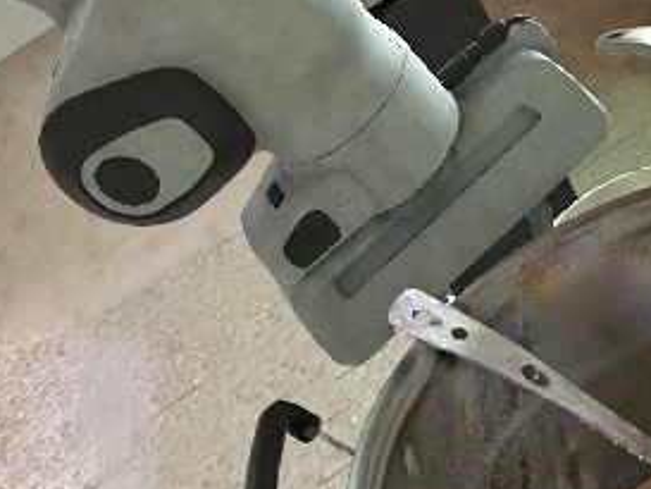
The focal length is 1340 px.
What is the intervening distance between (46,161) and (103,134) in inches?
1.91

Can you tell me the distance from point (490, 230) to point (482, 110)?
6.9 centimetres

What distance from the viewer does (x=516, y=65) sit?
2.269 feet

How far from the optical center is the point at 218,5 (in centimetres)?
61.0

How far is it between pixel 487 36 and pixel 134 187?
196mm

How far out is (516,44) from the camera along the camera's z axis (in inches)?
27.55

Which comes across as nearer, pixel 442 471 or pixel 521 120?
pixel 442 471

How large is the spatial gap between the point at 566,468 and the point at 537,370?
10.4 cm

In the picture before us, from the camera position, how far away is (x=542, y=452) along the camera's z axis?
0.705 m

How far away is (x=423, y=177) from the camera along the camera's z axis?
67.1 centimetres

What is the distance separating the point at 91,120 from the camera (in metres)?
0.646

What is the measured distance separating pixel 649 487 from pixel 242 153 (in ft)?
0.951

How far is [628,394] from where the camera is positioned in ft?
2.342

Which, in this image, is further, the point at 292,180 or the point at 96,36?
the point at 292,180

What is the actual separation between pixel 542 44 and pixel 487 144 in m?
0.059

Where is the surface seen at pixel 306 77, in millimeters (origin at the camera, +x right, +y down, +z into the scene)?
(-9, -78, 633)

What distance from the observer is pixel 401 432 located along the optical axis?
24.88 inches

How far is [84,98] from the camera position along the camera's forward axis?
64.9 centimetres

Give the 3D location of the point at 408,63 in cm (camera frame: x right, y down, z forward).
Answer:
(4.1, -8.9, 66.7)

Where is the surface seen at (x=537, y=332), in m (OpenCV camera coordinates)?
(0.109, 0.045, 0.679)
